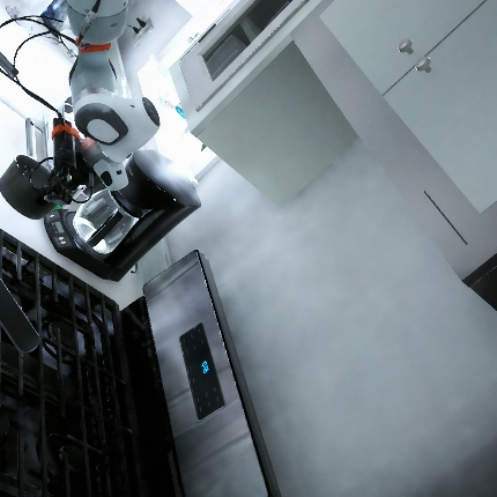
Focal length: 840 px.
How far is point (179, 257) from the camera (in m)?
2.341
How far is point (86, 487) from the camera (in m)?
1.516
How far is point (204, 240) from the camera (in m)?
2.291
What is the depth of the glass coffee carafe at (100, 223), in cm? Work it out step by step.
Real size ≈ 13.4 cm
Edge pixels: (83, 241), (119, 204)
Size in pixels = √((119 - 83)² + (241 - 204)²) = 52 px
Depth = focal length × real size / size in pixels = 840 × 13.4 / 52 = 216.5 cm
